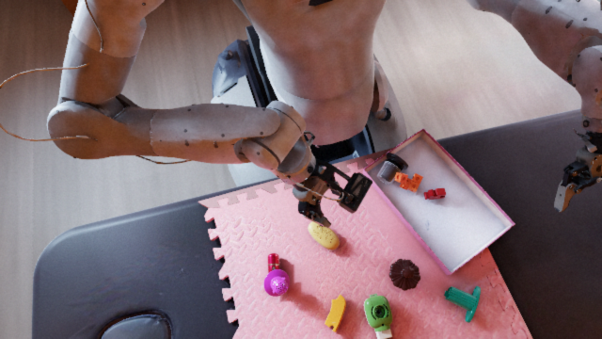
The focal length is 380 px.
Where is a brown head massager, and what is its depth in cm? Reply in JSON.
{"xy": [401, 277], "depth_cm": 79.9}
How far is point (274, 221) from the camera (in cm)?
89.2
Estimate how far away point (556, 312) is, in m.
0.813
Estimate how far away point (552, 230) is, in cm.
87.8
